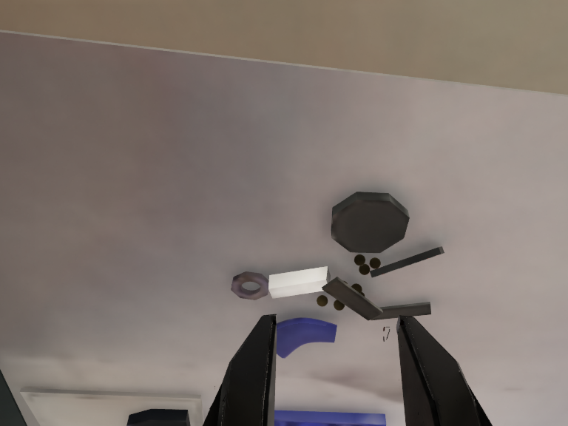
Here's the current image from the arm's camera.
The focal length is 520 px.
how far away is the dark grey cover @ (376, 214) from the camera in this shot
A. 9 centimetres
B. 6 centimetres
C. 21 centimetres
D. 14 centimetres
Answer: D
Find the real distance, not the image one, between the washer @ (241, 278) and the blue-purple curved block @ (289, 335).
A. 6 centimetres
B. 3 centimetres
Answer: B
Q: distance between the dark grey cover @ (376, 214) and the white rectangular block @ (300, 279)?
A. 2 centimetres
B. 3 centimetres
C. 1 centimetre
D. 7 centimetres
Answer: B
Which is closer to the camera if you compare pixel (70, 390) and the washer @ (241, 278)?
A. the washer @ (241, 278)
B. pixel (70, 390)
Answer: A
Where along the depth axis is the white rectangular block @ (300, 279), counting from the camera?
A. 8 centimetres
B. 16 centimetres
C. 4 centimetres
Answer: B
Of the two, pixel (458, 380) and the blue-purple curved block @ (289, 335), which one is farther back?
A. the blue-purple curved block @ (289, 335)
B. pixel (458, 380)
Answer: A
Compute the depth of pixel (342, 307) in camera coordinates.
A. 173 centimetres
B. 17 centimetres
C. 37 centimetres
D. 80 centimetres
Answer: B
